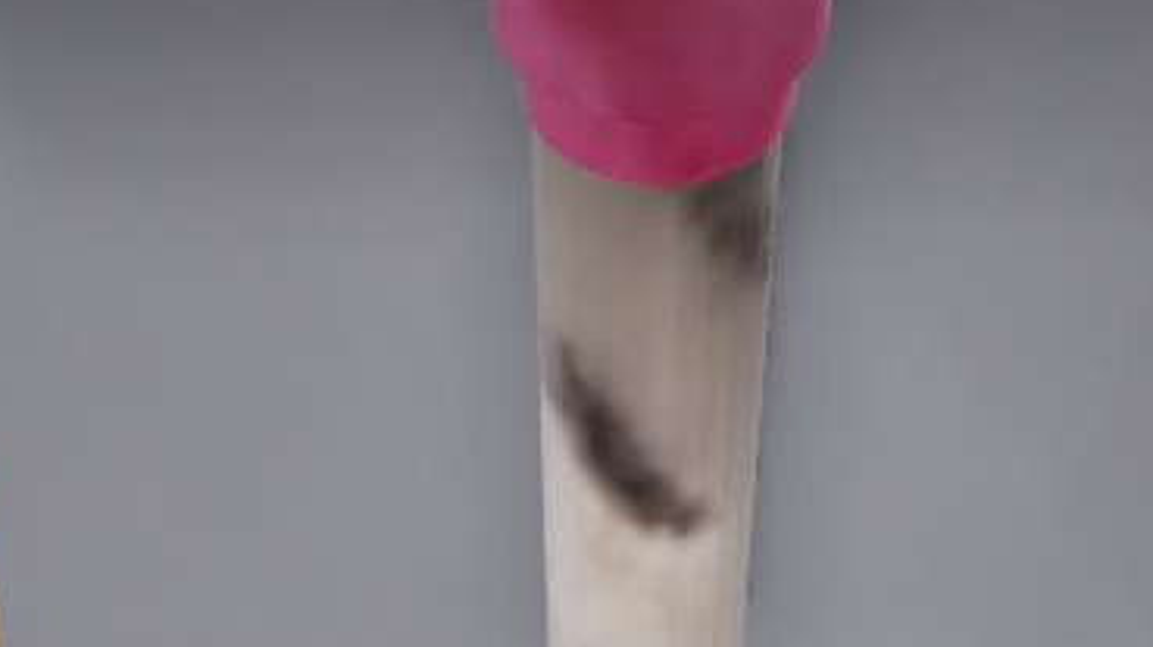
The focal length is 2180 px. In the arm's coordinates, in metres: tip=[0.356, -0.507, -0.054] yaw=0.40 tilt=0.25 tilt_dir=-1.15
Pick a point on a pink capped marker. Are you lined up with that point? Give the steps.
Pink capped marker: at (679, 264)
Going straight down, the gripper lands at: (646, 7)
Gap right in the image ≈ 0.002 m
Gap up in the image ≈ -0.021 m
Image right, in the arm's axes = (cos(yaw), sin(yaw)) = (cos(0.40), sin(0.40)) = (0.921, 0.389)
Image up, in the arm's axes = (-sin(yaw), cos(yaw)) = (-0.389, 0.921)
Move = gap right · image right + gap up · image up = 0.002 · (0.921, 0.389) + (-0.021) · (-0.389, 0.921) = (0.010, -0.019) m
Target = tip + move = (0.356, -0.507) + (0.010, -0.019) = (0.366, -0.526) m
Distance to move = √(0.010² + (-0.019)²) = 0.021 m
Lined up (within 0.02 m)? 0.021 ≥ 0.02, so no
